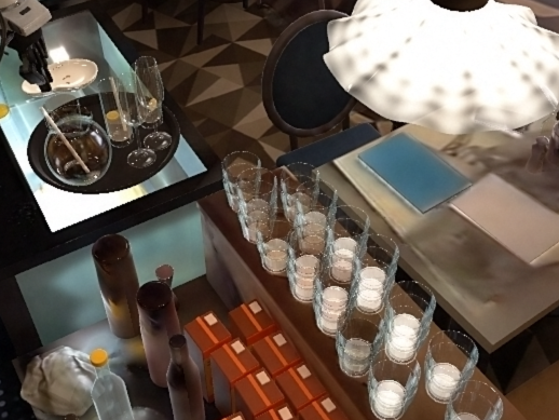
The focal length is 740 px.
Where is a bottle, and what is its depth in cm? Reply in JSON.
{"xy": [121, 418], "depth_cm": 145.8}
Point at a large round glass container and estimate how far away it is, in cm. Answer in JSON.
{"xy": [83, 154], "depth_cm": 158.1}
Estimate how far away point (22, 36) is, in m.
1.385
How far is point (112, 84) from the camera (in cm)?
161.7
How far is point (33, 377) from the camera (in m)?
1.590
